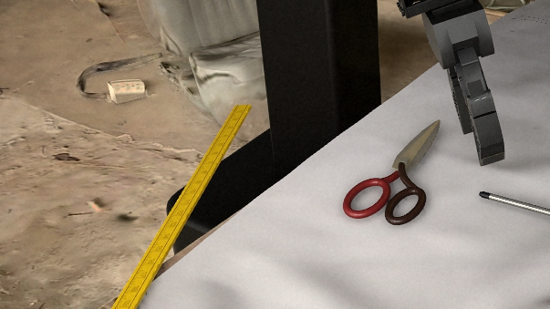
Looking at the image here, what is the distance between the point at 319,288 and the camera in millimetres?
1001

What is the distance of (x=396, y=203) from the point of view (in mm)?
1120

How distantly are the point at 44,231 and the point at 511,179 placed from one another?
1.577 metres

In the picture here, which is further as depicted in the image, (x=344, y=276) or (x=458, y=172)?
(x=458, y=172)

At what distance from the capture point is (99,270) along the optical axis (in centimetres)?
229.7

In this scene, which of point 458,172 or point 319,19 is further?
point 319,19

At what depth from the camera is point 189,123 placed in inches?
112.81

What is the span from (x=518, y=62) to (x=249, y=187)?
0.714 meters

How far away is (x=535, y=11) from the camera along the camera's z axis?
1.546 meters

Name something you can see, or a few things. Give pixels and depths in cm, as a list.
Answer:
- thin shiny rod (522,205): 109.3 cm
- scissors (400,170): 116.3 cm
- yellow ruler (207,166): 125.9 cm

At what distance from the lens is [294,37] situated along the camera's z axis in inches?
69.77

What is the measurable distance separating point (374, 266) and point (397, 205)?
0.375ft

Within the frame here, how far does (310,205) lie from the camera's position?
45.12 inches

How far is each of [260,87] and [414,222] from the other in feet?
5.207

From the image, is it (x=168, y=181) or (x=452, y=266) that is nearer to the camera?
(x=452, y=266)

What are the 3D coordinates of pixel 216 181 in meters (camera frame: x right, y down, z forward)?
(-0.119, 0.056, 1.990)

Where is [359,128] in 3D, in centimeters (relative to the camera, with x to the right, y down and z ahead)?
(11.2, -3.4, 128.9)

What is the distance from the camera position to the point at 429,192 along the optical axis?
114.1 cm
